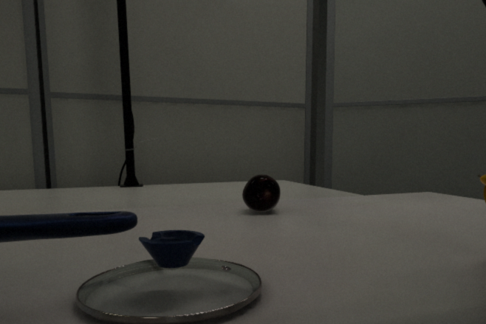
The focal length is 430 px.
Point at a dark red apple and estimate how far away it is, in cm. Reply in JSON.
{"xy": [264, 196], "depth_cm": 86.2}
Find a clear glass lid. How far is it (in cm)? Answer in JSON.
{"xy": [147, 290], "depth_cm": 36.1}
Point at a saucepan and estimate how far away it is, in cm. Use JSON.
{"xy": [75, 225], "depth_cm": 22.8}
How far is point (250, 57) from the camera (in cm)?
167.6
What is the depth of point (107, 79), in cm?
147.5
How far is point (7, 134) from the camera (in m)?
1.365
